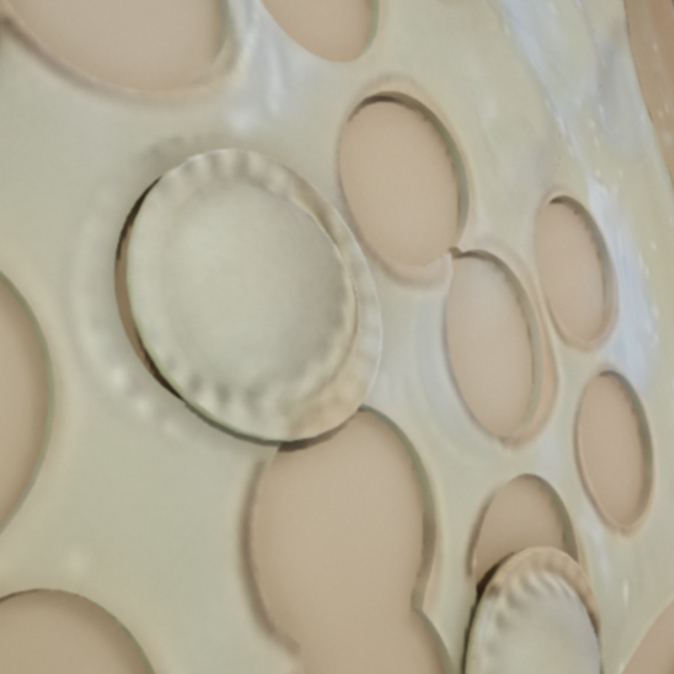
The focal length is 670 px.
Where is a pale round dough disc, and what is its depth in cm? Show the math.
Pixel: (269, 342)
Opposite edges: (168, 171), (337, 425)
Size in the image = √((337 - 168)² + (425 - 171)²) = 305 px
Real size ≈ 5.0 cm
Depth = focal length × real size / size in the image = 670 × 5.0 / 305 = 11.0 cm
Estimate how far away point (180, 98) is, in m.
0.112
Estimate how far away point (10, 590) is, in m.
0.081
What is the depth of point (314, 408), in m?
0.113
